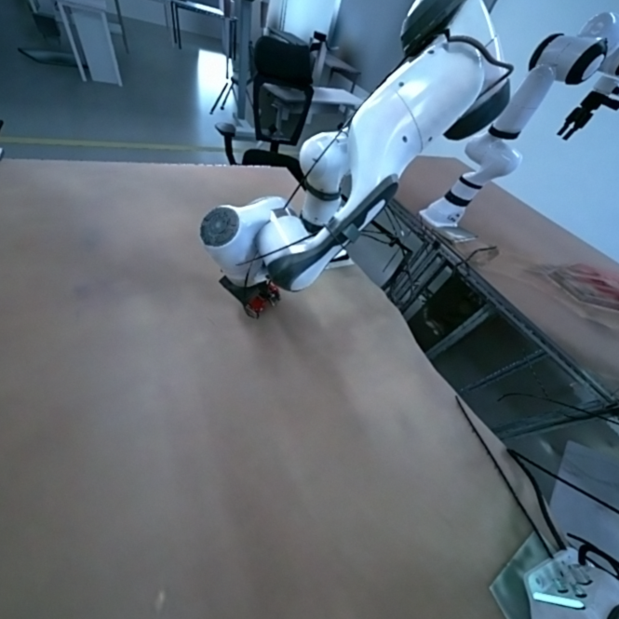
Let me know the depth of the office chair at (292, 102).
1: 104.0 centimetres
2: 31.6 centimetres
3: 57.4 centimetres
4: 188.6 centimetres
4
What's the distance from my viewpoint to the surface at (489, 554)?
1: 52.5 centimetres
2: 207.1 centimetres
3: 26.4 centimetres
4: 104.2 centimetres
1
Tell me the distance from the viewpoint to the surface at (6, 404).
1: 94.8 centimetres
2: 433.9 centimetres
3: 202.8 centimetres
4: 44.3 centimetres
4
